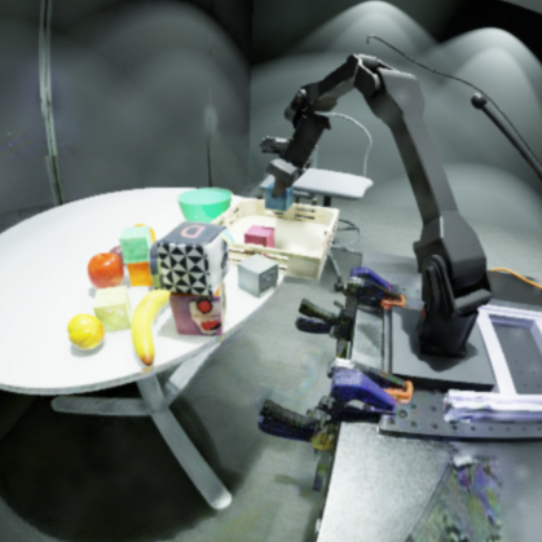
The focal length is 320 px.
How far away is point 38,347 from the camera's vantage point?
43.5 centimetres

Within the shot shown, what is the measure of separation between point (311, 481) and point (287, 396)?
0.396 metres

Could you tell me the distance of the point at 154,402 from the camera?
1.092m

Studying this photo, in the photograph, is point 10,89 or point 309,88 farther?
point 10,89

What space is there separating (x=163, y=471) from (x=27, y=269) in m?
0.794

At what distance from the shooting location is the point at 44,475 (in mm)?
815

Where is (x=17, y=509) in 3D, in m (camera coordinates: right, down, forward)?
(-0.906, 0.857, 0.660)

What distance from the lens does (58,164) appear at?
1108mm

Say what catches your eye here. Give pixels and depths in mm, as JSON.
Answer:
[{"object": "blue block", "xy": [277, 203], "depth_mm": 747}, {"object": "patterned cube", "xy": [199, 243], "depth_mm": 413}, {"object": "red round fruit", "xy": [98, 269], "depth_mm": 540}, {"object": "yellow green block", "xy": [105, 305], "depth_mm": 459}, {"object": "banana", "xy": [139, 331], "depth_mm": 442}, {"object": "grey block", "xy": [251, 280], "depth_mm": 577}]

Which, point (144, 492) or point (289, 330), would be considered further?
point (289, 330)

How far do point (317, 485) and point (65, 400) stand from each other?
116.2cm

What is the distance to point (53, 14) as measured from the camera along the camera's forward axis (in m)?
0.782

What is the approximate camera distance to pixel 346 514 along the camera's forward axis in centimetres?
23.4

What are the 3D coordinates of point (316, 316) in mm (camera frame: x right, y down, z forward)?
(82, 83, 577)

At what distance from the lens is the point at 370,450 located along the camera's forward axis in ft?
0.963

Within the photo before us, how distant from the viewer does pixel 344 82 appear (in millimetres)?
464

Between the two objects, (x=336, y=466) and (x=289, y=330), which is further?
(x=289, y=330)

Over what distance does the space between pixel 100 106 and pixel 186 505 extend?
5.564ft
